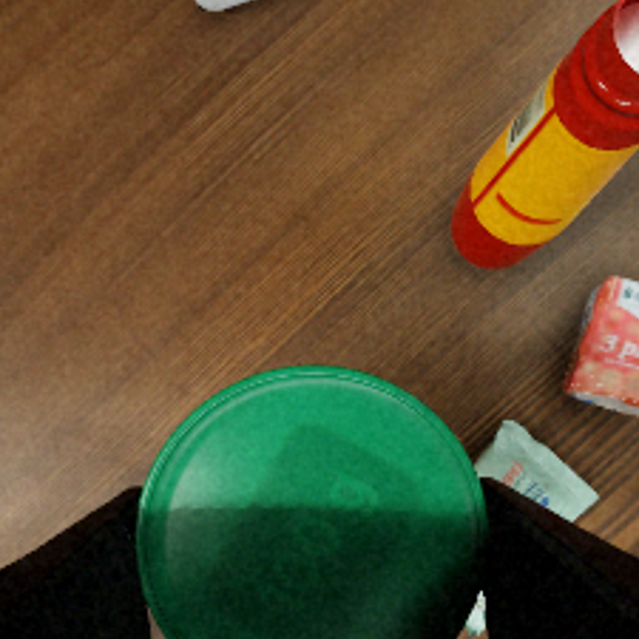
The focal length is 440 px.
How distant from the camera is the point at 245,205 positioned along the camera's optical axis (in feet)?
1.067

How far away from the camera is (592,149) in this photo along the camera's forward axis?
0.660 ft

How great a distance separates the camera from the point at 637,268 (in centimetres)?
31.8

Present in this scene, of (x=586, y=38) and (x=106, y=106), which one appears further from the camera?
(x=106, y=106)

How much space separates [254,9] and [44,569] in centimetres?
38.2

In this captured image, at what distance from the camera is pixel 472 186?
272 millimetres

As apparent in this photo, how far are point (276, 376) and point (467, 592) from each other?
0.178 feet

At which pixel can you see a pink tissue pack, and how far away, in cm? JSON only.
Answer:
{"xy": [620, 350], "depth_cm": 27.2}

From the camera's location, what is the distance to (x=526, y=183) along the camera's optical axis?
23.1cm

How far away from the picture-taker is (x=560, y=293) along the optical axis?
1.023 ft

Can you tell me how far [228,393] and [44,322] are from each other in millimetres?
278

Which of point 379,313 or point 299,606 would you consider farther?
point 379,313

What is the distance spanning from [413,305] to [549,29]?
0.208 metres

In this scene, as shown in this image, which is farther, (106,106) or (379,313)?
(106,106)

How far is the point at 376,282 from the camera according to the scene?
12.28 inches

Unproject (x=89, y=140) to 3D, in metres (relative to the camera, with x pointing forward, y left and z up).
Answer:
(0.336, 0.154, 0.104)

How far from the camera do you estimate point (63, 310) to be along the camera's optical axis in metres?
0.303

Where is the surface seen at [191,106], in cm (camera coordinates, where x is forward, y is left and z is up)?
(34.4, 8.6, 12.6)
